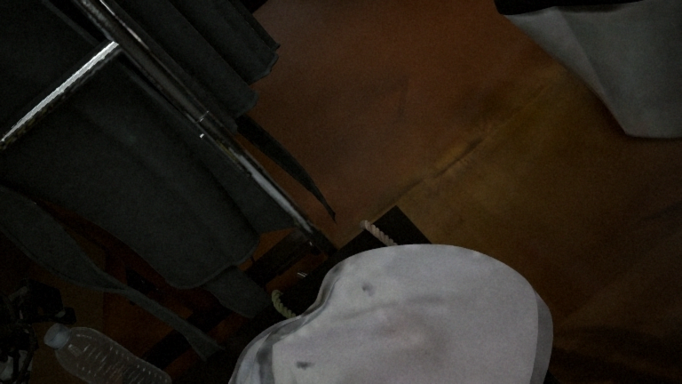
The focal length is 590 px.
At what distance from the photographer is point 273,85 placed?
2.40 metres

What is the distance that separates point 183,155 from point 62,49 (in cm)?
19.5

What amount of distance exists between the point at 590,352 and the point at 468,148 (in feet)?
2.11

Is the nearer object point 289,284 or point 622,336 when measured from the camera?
point 622,336

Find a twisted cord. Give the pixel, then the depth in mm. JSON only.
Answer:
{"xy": [381, 236], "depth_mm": 810}

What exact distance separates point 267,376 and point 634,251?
29.97 inches

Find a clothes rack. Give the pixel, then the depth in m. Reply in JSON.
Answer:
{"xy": [150, 65], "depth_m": 0.641}

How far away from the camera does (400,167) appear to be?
5.359 feet

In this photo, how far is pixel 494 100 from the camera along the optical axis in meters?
1.59

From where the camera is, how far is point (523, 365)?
56.9 cm

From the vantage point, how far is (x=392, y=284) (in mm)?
707

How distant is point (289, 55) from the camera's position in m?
2.49

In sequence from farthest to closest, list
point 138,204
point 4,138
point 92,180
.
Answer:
point 138,204 > point 92,180 > point 4,138

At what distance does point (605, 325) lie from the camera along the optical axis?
1.05 m

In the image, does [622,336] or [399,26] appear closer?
[622,336]

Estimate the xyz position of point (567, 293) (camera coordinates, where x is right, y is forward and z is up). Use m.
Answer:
(0.432, 1.126, -0.194)

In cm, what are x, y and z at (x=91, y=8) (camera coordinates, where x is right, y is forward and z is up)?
(-25.1, 59.4, 18.5)

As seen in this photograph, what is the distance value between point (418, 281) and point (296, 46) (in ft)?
6.51

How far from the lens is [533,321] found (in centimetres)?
59.0
